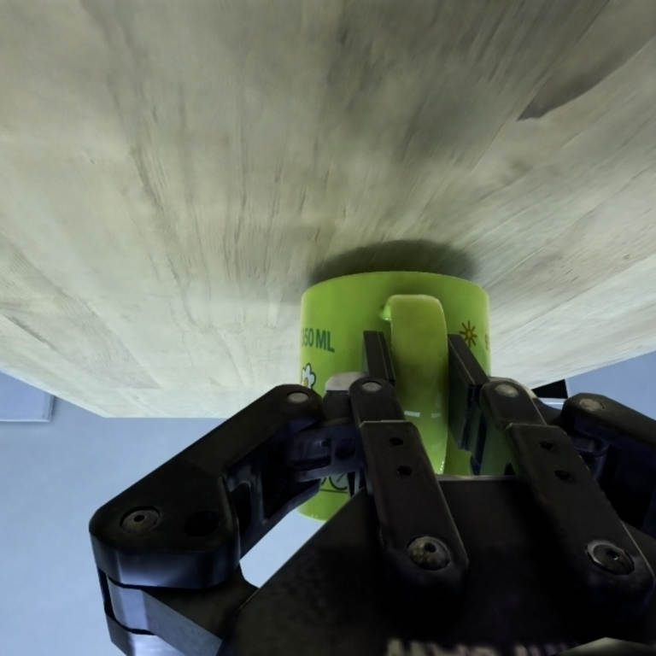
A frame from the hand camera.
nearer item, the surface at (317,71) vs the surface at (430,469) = The surface at (430,469).
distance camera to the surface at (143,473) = 63 inches.
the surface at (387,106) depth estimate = 5 inches.
